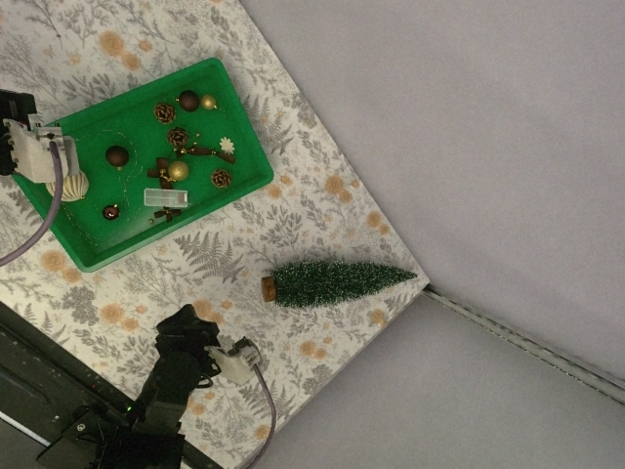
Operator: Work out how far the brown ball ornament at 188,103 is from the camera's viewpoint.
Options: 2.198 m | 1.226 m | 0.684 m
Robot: 0.684 m
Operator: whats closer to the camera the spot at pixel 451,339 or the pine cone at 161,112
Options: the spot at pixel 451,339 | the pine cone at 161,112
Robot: the pine cone at 161,112
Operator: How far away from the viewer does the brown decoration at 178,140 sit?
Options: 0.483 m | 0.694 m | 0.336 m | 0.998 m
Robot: 0.694 m
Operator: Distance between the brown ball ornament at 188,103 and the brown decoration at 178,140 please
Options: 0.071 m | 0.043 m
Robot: 0.071 m
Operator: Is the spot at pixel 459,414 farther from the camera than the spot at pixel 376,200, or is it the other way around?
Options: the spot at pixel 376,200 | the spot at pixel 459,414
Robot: the spot at pixel 376,200
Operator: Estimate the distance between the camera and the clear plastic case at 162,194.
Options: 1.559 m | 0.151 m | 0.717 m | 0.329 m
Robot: 0.717 m
